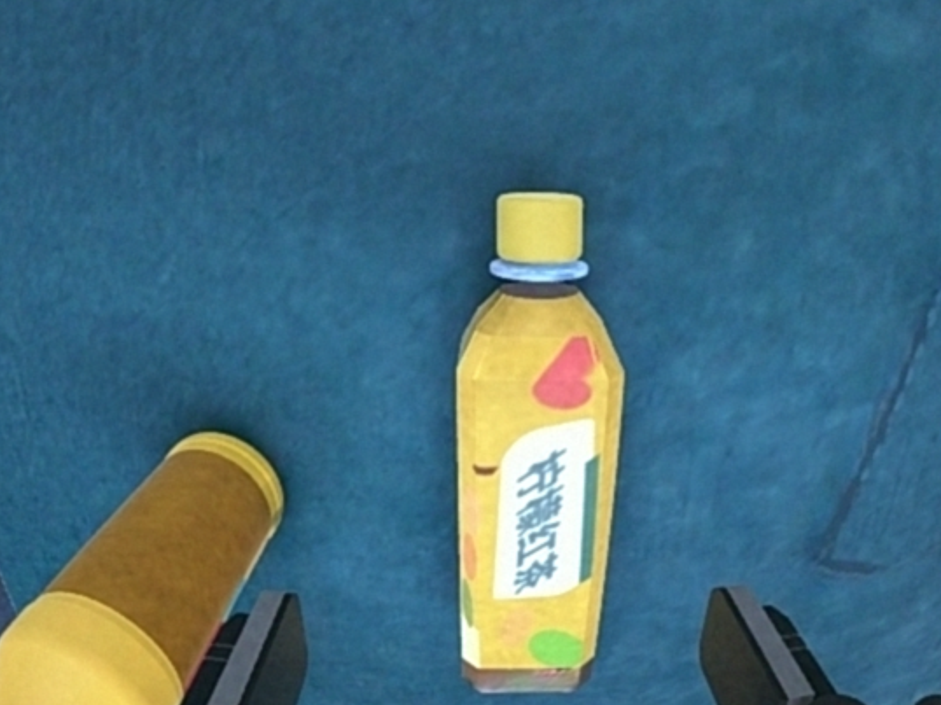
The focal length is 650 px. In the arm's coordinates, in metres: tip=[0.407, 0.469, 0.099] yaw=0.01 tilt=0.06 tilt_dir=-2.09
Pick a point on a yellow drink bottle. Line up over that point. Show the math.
Yellow drink bottle: pixel (548, 621)
Spot straight below the gripper: (502, 439)
Gap right in the picture ~ 0.019 m
Gap up in the picture ~ -0.080 m
Picture right, in the arm's axes = (cos(yaw), sin(yaw)) = (cos(0.01), sin(0.01)) = (1.000, 0.010)
Picture up, in the arm's axes = (-sin(yaw), cos(yaw)) = (-0.010, 1.000)
Move = gap right * picture right + gap up * picture up = 0.019 * (1.000, 0.010) + (-0.080) * (-0.010, 1.000) = (0.020, -0.080) m
Target = tip + move = (0.407, 0.469) + (0.020, -0.080) = (0.427, 0.389) m
Distance to move = sqrt(0.020**2 + (-0.080)**2) = 0.082 m
Lined up already (within 0.02 m)? 0.082 >= 0.02, so no
